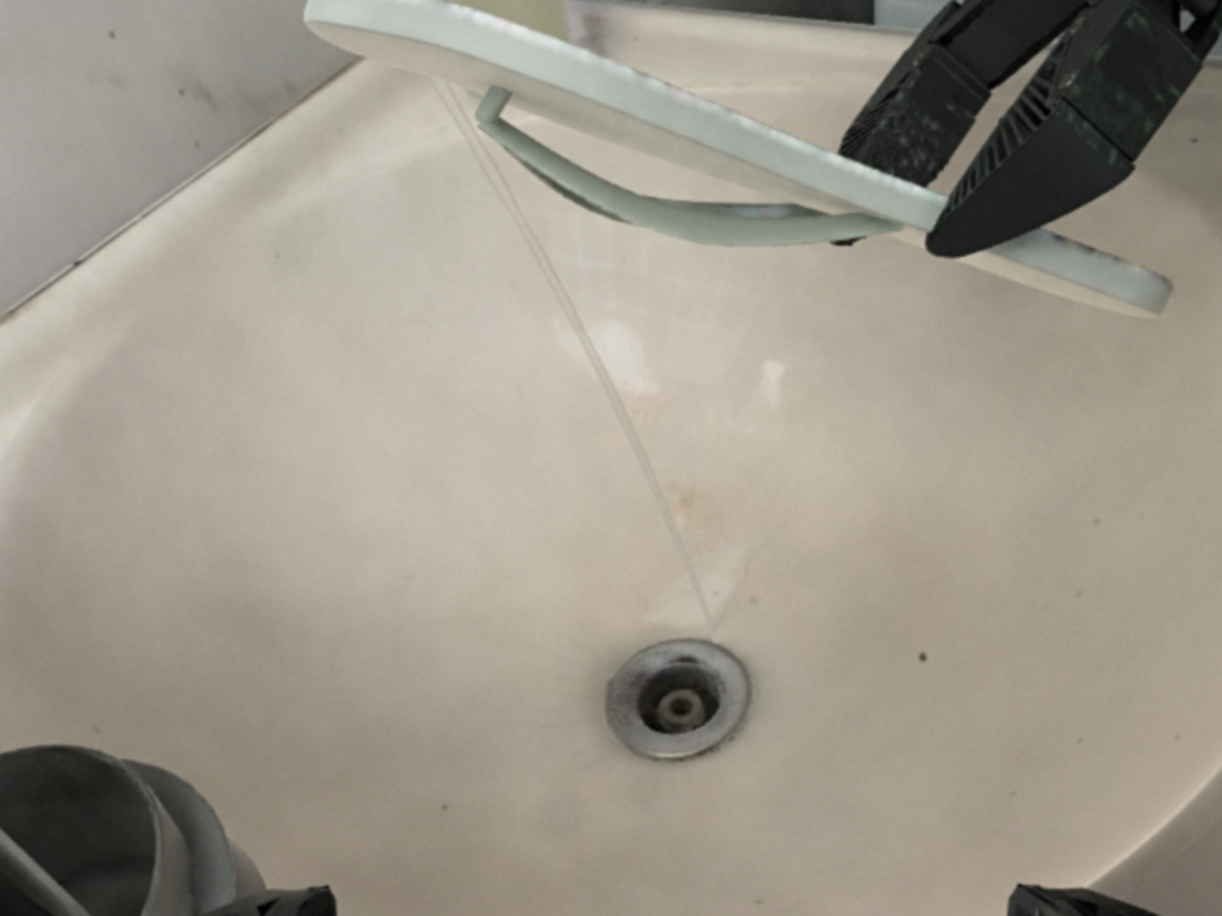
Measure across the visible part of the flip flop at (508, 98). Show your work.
Physical size ≈ 15.7 cm
Edges: (304, 15), (853, 238)
Size in pixels = sqrt((853 - 304)^2 + (238 - 15)^2) = 593 px
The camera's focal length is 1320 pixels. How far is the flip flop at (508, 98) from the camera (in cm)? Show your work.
Distance = focal length * physical size / size in pixels = 1320 * 15.7 / 593 = 34.9 cm
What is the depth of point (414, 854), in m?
0.495
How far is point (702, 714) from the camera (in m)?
0.579
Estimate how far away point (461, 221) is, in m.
0.646
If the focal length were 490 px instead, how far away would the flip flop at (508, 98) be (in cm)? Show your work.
Distance = focal length * physical size / size in pixels = 490 * 15.7 / 593 = 13.0 cm
